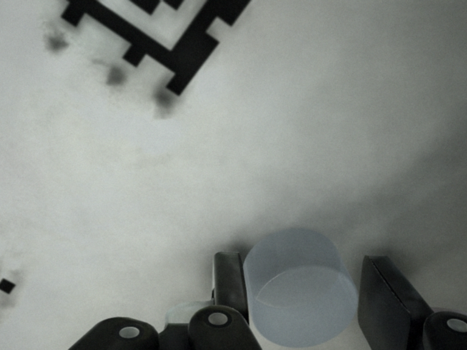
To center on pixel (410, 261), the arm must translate right.
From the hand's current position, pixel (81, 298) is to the left.
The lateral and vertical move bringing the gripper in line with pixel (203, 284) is 27 mm to the left and 5 mm down.
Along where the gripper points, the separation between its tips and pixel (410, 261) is 10 mm.
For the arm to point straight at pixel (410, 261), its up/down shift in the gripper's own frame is 2 mm up.
